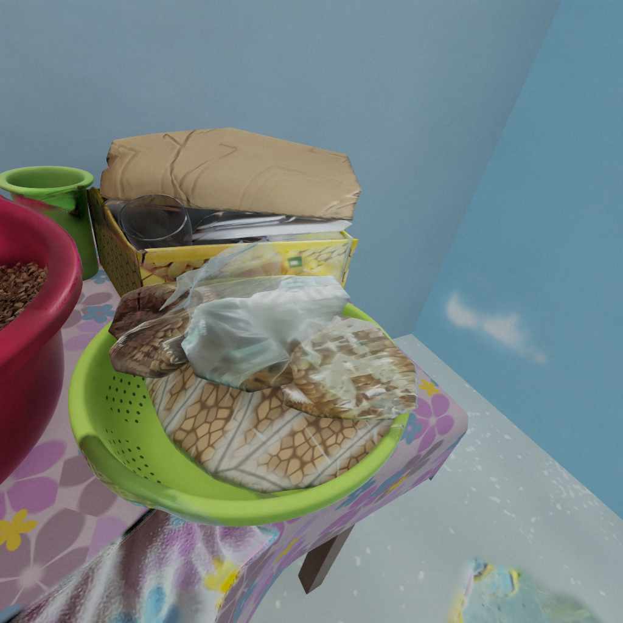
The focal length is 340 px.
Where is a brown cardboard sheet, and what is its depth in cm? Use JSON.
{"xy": [221, 173], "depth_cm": 49.1}
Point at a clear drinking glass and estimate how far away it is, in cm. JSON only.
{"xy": [174, 229], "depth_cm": 50.7}
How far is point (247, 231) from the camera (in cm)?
47.9
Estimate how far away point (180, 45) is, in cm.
77.8
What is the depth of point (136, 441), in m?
0.35
